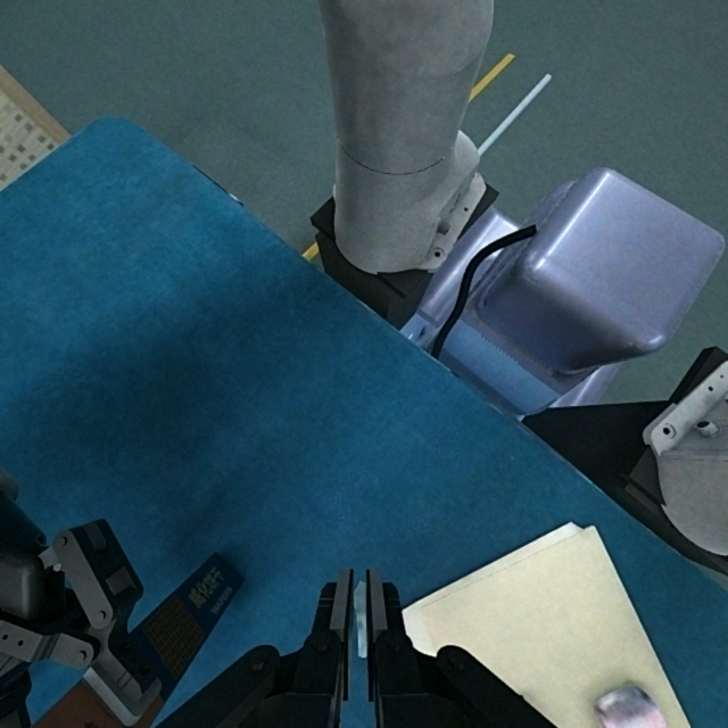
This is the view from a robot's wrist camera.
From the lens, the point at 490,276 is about forty-nine centimetres away.
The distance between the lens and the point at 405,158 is twenty-two centimetres.
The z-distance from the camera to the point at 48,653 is fifteen centimetres.
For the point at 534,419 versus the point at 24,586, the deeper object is the point at 534,419.
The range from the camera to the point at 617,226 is thirty-six centimetres.
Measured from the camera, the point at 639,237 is thirty-six centimetres away.
